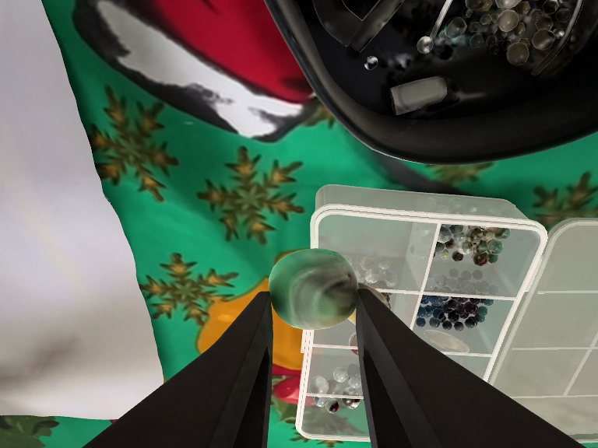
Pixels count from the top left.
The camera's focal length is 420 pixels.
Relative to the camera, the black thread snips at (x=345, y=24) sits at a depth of 12.5 cm.
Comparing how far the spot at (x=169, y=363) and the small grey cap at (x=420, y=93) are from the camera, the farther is the spot at (x=169, y=363).
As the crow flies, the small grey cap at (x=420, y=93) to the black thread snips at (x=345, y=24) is 4.0 cm.
